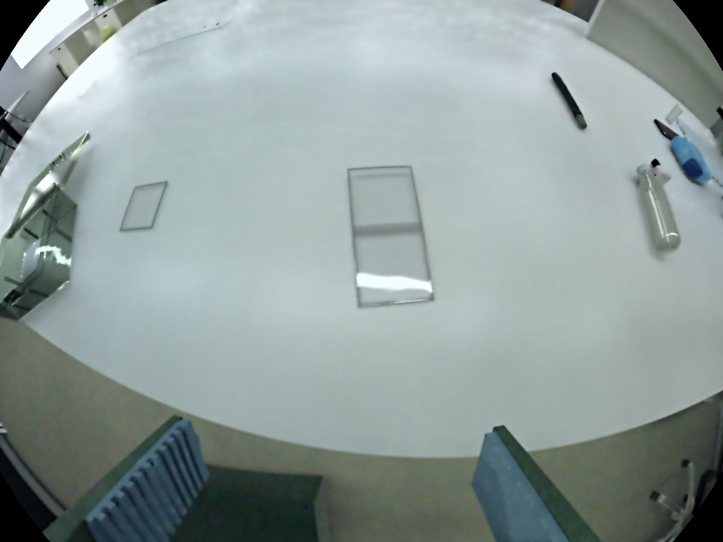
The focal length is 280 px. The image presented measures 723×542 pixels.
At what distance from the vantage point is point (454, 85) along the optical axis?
0.27 meters

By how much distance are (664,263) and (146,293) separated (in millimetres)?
527

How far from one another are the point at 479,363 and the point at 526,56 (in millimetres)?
475

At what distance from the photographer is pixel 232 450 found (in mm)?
770

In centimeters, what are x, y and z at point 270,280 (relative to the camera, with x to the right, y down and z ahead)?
(-6.2, 0.7, 18.9)

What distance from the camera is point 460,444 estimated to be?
0.15 metres

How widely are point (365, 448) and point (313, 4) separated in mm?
667

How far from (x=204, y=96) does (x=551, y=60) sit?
21.63 inches

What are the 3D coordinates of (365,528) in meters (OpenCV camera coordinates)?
(0.014, 0.869, 0.681)

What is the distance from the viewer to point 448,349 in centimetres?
17.4

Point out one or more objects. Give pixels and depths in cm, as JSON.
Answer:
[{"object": "clear grey-green hinged box", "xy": [38, 267], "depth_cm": 14.1}, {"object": "clear plastic panel", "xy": [379, 235], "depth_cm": 19.5}, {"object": "black marker pen", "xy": [570, 99], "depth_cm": 25.9}, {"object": "translucent bottle", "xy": [659, 228], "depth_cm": 18.2}]

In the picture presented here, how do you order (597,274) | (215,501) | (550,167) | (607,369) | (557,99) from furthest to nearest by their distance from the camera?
1. (215,501)
2. (557,99)
3. (550,167)
4. (597,274)
5. (607,369)

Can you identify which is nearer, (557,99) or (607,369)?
(607,369)

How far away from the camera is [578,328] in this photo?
0.576 feet

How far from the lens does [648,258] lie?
7.72 inches

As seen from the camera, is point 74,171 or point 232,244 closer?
point 232,244

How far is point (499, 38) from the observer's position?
0.33 meters

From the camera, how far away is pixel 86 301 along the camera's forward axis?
0.18 m
